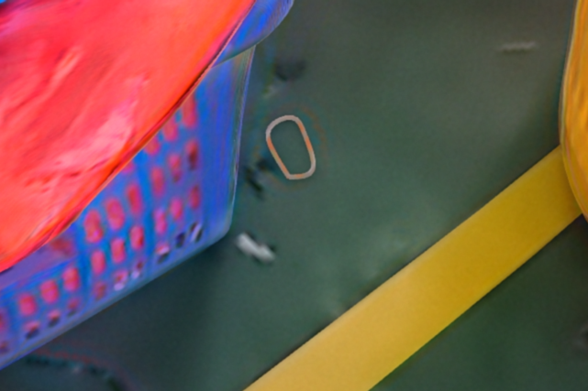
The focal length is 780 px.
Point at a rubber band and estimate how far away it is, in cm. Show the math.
Pixel: (282, 168)
Edges: (273, 157), (308, 139)
Size in the image = √((308 − 273)² + (157 − 139)²) = 39 px
True size ≈ 3.2 cm
Depth = focal length × true size / size in the image = 780 × 3.2 / 39 = 64.0 cm
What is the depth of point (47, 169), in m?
0.279
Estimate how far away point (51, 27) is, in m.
0.294
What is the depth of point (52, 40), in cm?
29.2
